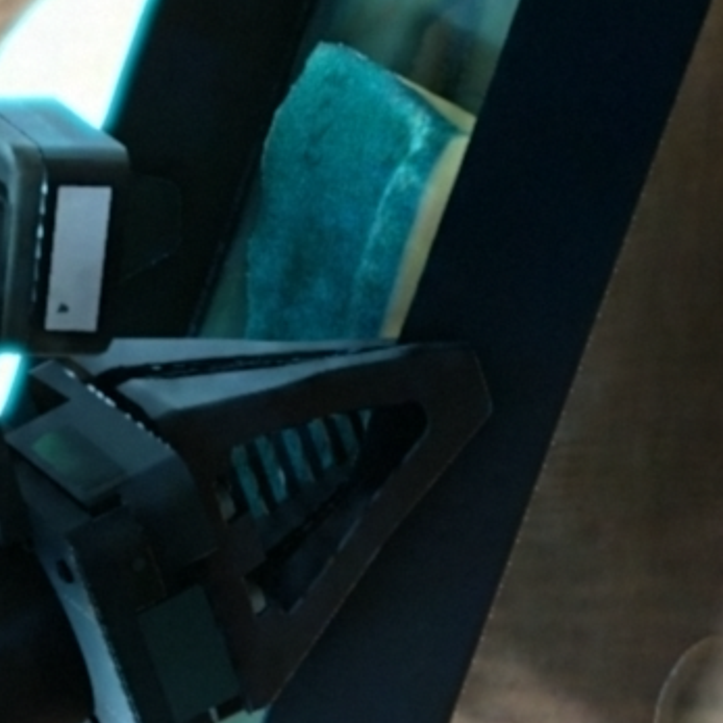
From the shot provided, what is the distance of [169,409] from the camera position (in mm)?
1025

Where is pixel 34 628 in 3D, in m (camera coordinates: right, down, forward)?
(-0.062, 0.050, 1.021)

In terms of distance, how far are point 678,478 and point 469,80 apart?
10.4 centimetres

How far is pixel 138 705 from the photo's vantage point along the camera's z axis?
1008 mm

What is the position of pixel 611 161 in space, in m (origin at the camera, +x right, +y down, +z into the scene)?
(0.050, -0.040, 1.077)

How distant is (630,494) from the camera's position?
3.948 feet

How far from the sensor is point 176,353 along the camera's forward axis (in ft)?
3.47

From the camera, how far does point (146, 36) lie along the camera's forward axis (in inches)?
48.26

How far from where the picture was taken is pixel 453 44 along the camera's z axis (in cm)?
115.8

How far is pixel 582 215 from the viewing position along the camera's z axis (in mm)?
1077

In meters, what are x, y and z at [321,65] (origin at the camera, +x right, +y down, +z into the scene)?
(-0.009, -0.064, 1.164)

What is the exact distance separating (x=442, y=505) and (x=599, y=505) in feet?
0.46

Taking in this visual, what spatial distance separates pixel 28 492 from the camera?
3.328 feet

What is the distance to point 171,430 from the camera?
3.364ft
